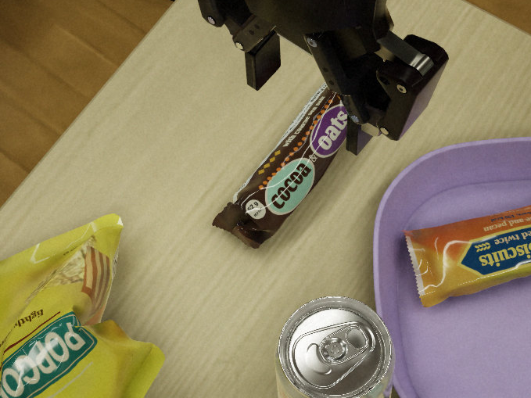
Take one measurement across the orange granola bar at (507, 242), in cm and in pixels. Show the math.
Real size ≈ 4.0 cm
Opposite edges: (501, 211), (515, 279)
Apparent size = √((515 - 501)² + (279 - 211)²) = 69 px
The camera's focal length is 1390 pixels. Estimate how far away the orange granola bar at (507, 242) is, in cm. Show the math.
Distance from the camera = focal length × real size / apparent size = 1390 × 4.0 / 69 = 80.6 cm
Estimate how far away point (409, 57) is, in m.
0.64
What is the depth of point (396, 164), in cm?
81.8
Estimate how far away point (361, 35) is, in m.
0.64
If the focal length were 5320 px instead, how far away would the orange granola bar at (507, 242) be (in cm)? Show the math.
Distance from the camera = focal length × real size / apparent size = 5320 × 4.0 / 69 = 308.4 cm
